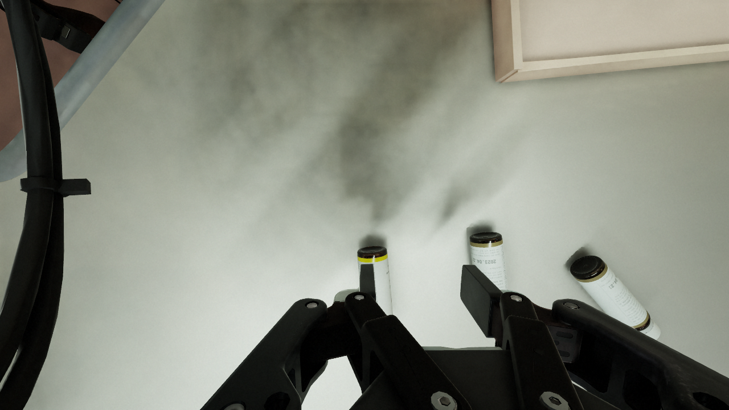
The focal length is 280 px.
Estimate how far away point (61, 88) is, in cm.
22.0
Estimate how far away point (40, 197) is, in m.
0.083
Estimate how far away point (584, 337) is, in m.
0.112
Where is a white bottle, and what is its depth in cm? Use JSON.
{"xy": [630, 307], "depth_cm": 21.2}
